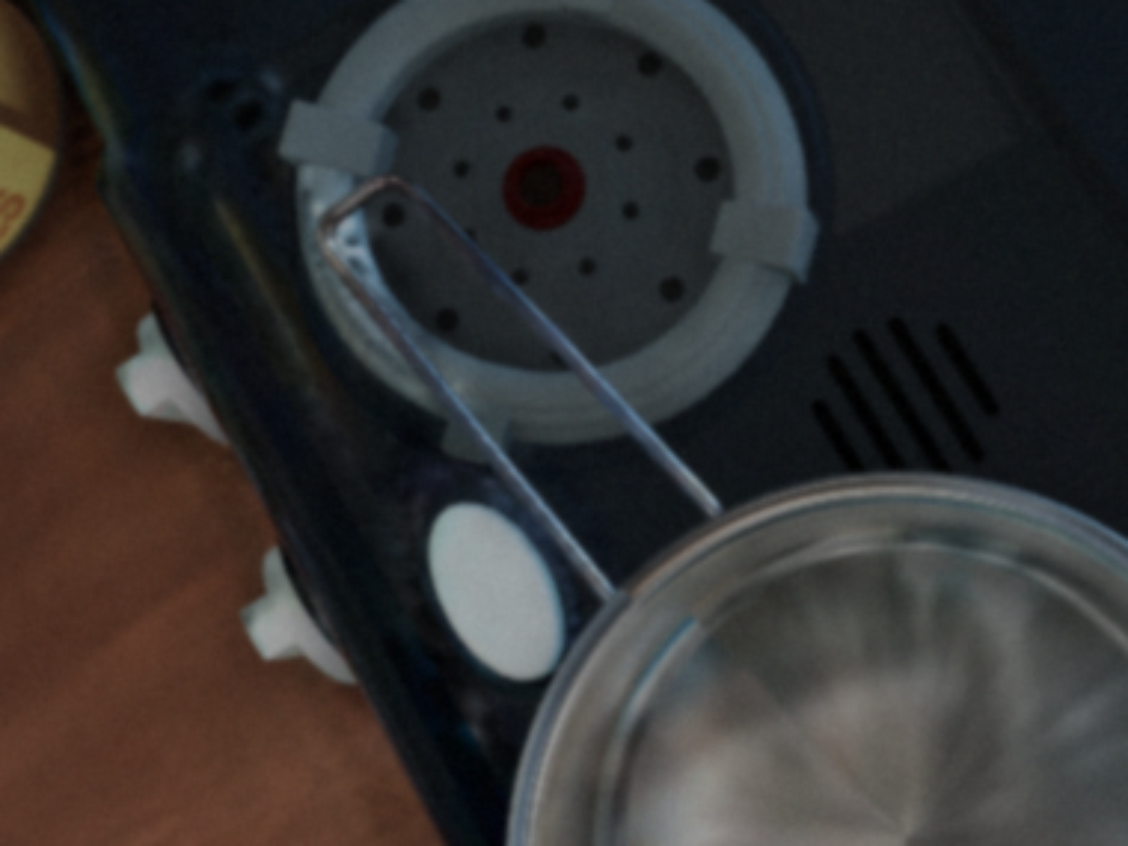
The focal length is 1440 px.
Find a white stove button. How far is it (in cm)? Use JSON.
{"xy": [476, 583], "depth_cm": 22.2}
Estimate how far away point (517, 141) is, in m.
0.227
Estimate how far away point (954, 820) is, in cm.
20.0
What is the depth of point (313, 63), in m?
0.237
